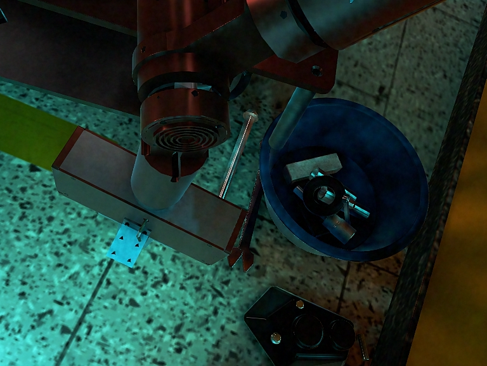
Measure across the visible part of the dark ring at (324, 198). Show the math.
Physical size ~ 6.0 cm
Opposite edges: (324, 175), (324, 216)
Apparent size = 216 - 175 = 41 px
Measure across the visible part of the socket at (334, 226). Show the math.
Physical size ~ 2.5 cm
Opposite edges: (330, 232), (342, 218)
Apparent size = sqrt((342 - 330)**2 + (232 - 218)**2) = 18 px
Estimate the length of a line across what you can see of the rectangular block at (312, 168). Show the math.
Physical size ~ 9.2 cm
Opposite edges: (283, 176), (339, 161)
Apparent size = sqrt((339 - 283)**2 + (176 - 161)**2) = 58 px
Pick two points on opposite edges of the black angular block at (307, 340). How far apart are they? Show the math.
Physical size ~ 13.3 cm
Opposite edges: (246, 312), (346, 358)
Apparent size = sqrt((346 - 246)**2 + (358 - 312)**2) = 110 px
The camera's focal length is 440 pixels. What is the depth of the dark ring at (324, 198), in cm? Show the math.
Distance = focal length * physical size / apparent size = 440 * 6.0 / 41 = 64.4 cm
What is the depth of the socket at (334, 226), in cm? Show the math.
Distance = focal length * physical size / apparent size = 440 * 2.5 / 18 = 61.1 cm
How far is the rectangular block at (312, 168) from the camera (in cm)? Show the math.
Distance = focal length * physical size / apparent size = 440 * 9.2 / 58 = 69.8 cm
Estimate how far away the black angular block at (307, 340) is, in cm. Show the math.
Distance = focal length * physical size / apparent size = 440 * 13.3 / 110 = 53.2 cm
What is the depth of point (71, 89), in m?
0.509
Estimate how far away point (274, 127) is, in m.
0.598
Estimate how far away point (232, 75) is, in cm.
26.4
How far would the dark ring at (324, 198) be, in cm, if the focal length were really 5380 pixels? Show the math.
Distance = focal length * physical size / apparent size = 5380 * 6.0 / 41 = 787.3 cm
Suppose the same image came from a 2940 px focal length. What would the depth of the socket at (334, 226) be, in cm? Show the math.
Distance = focal length * physical size / apparent size = 2940 * 2.5 / 18 = 408.3 cm
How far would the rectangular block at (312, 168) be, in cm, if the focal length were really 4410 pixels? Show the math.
Distance = focal length * physical size / apparent size = 4410 * 9.2 / 58 = 699.5 cm
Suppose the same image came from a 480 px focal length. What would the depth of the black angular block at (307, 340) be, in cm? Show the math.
Distance = focal length * physical size / apparent size = 480 * 13.3 / 110 = 58.0 cm
